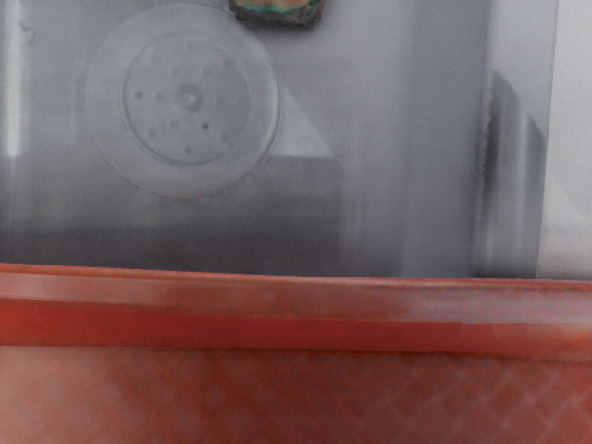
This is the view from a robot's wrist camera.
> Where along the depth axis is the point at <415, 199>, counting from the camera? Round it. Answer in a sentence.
In this image, the depth of the point at <415, 199> is roughly 20 cm.
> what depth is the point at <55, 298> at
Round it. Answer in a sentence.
The point at <55, 298> is at a depth of 13 cm.
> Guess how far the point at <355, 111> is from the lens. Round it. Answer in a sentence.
In camera coordinates, the point at <355, 111> has a depth of 22 cm.
